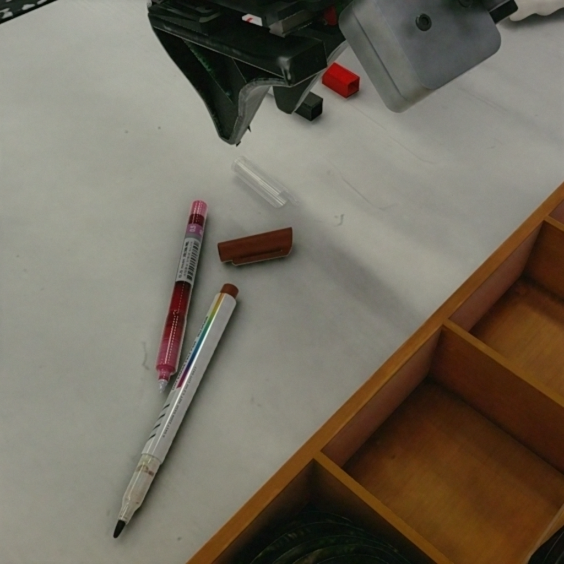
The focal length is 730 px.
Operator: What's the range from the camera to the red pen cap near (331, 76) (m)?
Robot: Around 0.485 m
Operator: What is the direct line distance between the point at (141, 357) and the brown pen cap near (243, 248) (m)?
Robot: Around 0.080 m
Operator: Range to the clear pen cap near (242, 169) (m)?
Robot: Around 0.430 m
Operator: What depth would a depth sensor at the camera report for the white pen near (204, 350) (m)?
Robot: Around 0.352 m
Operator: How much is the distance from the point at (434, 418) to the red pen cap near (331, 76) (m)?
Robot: Around 0.252 m
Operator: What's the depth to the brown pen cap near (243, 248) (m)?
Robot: Around 0.392 m
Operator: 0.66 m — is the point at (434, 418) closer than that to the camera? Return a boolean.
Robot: True
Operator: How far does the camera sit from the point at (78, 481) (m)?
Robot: Around 0.322 m
